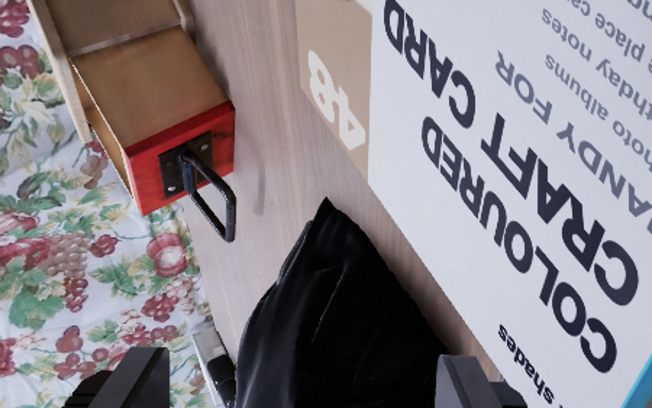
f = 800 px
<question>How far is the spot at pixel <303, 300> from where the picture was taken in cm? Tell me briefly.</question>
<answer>41.3 centimeters from the camera.</answer>
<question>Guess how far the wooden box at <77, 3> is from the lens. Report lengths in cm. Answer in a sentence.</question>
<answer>It's roughly 61.8 centimeters from the lens.</answer>
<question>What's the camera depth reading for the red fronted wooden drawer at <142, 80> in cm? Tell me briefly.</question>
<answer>Around 61.2 centimeters.</answer>
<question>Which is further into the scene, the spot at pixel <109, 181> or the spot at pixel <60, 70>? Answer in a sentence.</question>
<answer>That's the spot at pixel <109, 181>.</answer>
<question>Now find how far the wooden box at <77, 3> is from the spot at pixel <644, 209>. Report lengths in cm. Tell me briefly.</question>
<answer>Straight line: 53.6 centimeters.</answer>
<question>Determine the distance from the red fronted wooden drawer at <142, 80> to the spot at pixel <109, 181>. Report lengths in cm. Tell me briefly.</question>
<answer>Just about 53.0 centimeters.</answer>
